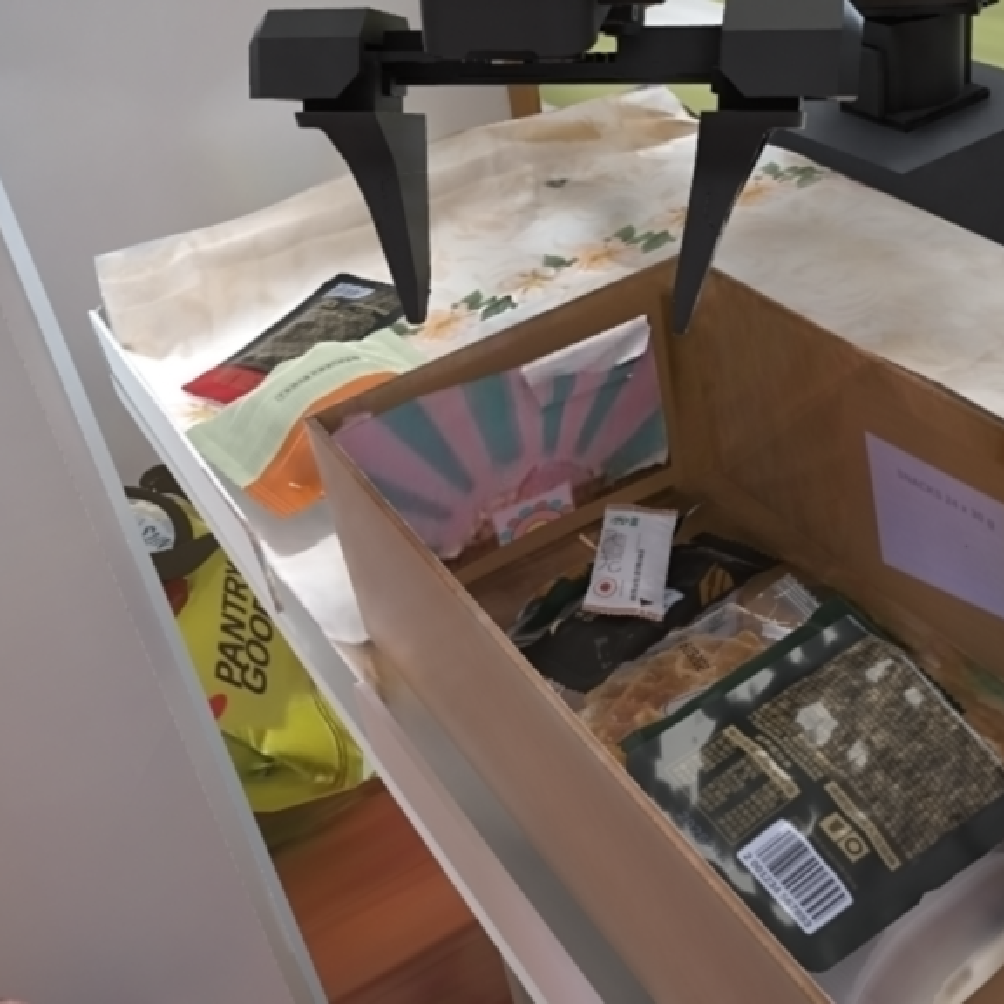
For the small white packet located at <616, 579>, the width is 25 mm.
